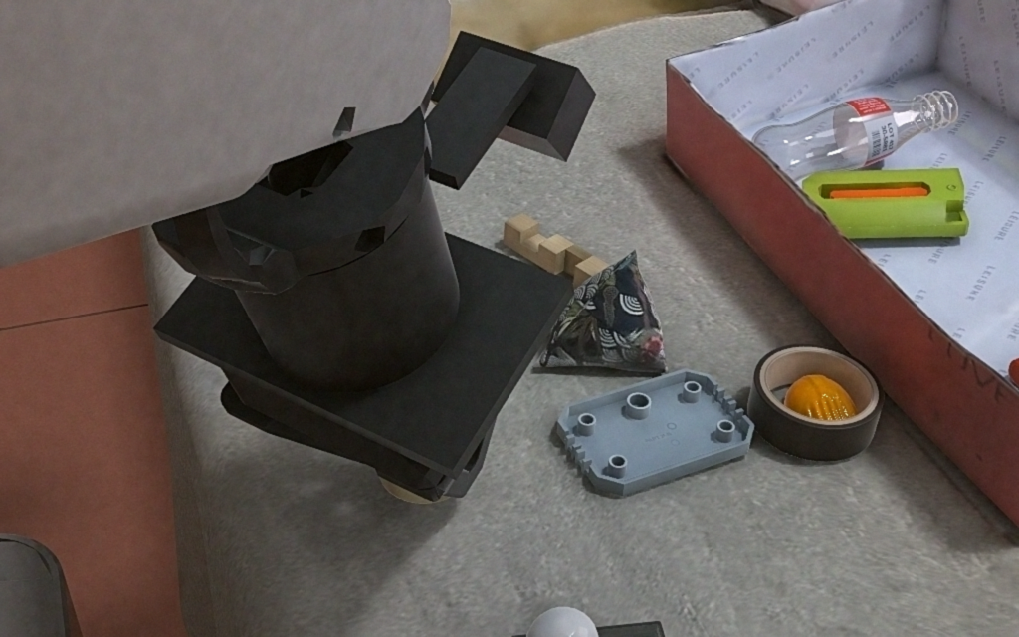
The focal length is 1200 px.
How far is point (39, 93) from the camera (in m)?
0.138
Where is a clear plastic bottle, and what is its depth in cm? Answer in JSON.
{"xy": [810, 144], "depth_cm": 56.7}
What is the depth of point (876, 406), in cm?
44.9
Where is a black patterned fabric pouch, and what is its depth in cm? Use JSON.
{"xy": [620, 330], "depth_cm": 47.1}
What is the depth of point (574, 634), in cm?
35.4
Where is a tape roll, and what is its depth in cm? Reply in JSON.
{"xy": [781, 422], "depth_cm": 44.5}
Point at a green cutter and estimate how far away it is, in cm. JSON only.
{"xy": [883, 196], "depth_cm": 54.3}
